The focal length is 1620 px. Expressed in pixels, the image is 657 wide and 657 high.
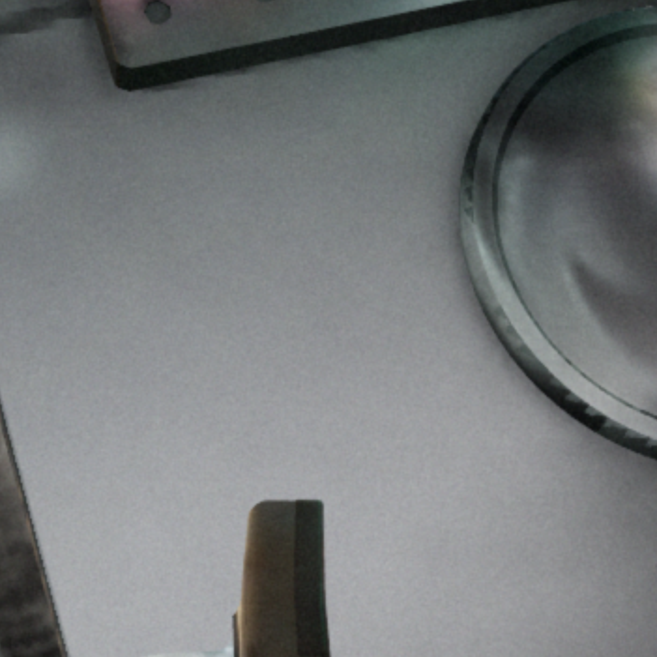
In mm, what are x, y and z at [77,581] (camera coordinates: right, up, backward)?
(-52, -52, -332)

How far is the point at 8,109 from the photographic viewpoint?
36.6 centimetres

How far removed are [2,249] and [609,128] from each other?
14.4 centimetres

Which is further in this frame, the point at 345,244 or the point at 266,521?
the point at 345,244

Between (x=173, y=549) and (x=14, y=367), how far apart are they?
5.2cm

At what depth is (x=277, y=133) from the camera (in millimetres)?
375

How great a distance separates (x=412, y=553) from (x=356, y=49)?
12.1cm

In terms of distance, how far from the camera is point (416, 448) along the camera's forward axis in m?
0.354

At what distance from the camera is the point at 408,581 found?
34.3 centimetres

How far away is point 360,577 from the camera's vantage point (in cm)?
34.2

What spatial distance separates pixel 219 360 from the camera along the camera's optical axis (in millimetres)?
353

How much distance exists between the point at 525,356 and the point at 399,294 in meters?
0.031

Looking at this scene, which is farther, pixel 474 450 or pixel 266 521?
pixel 474 450

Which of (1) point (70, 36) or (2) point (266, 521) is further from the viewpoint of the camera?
(1) point (70, 36)

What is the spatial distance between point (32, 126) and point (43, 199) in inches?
0.72

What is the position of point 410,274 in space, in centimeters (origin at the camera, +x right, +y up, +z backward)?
(1.9, 1.2, -36.8)

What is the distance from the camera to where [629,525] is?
0.356m

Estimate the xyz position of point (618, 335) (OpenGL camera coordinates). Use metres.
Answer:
(0.065, -0.002, -0.365)

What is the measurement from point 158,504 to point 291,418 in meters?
0.035

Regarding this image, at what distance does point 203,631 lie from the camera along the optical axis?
0.333m

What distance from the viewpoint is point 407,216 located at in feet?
1.223
